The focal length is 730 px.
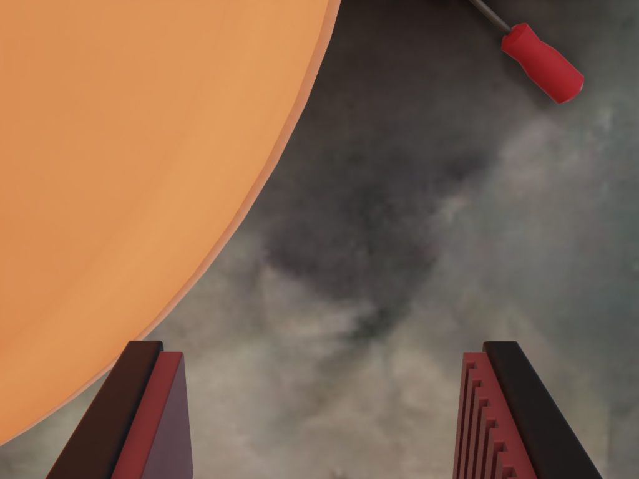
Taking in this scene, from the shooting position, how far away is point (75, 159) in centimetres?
12.8

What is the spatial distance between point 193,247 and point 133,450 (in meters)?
0.063

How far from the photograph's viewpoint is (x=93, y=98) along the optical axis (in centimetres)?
12.4

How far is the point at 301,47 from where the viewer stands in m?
0.125

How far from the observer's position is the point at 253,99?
0.127 metres

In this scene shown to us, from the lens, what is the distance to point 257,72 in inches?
4.96

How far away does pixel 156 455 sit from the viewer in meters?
0.082

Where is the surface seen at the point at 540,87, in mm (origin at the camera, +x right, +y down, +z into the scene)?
(172, -119, 566)

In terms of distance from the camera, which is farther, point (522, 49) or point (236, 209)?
point (522, 49)

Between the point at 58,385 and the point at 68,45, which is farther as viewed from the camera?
the point at 58,385

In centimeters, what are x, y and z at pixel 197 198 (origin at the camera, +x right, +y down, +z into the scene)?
(-2.2, -0.8, 13.4)

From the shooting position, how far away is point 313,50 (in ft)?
0.414

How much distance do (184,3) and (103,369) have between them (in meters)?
0.075

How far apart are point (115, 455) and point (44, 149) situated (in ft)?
0.221

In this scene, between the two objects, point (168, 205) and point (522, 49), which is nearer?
point (168, 205)

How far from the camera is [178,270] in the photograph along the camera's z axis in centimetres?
14.0
